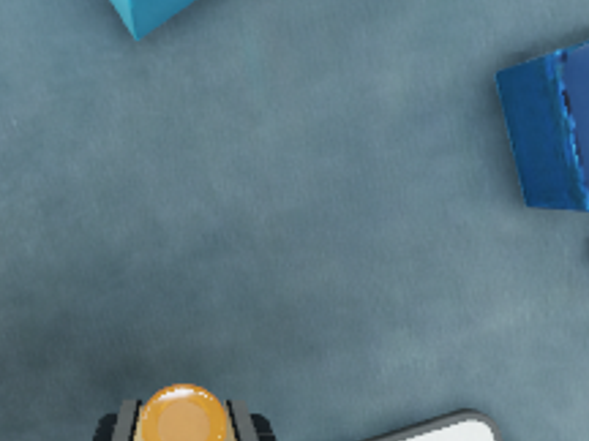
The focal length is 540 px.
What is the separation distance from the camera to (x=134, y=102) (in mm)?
229

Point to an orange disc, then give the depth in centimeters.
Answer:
[197,428], 17.8 centimeters

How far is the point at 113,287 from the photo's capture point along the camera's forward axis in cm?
23.2

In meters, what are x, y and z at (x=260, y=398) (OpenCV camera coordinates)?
(-0.019, 0.084, 0.251)

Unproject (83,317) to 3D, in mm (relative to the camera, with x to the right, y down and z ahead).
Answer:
(-98, 44, 230)

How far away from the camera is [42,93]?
220 millimetres

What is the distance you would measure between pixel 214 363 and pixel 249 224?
0.219ft

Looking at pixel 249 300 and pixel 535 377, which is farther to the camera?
pixel 535 377

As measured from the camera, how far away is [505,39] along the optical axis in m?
0.265

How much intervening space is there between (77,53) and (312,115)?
0.106m

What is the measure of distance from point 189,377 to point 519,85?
0.614 feet

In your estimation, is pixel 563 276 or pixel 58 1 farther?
pixel 563 276

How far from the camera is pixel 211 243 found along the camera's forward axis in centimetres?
24.1

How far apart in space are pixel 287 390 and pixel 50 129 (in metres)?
0.162

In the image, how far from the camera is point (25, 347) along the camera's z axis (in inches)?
8.84

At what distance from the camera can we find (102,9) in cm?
22.4

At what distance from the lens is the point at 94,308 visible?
9.09 inches
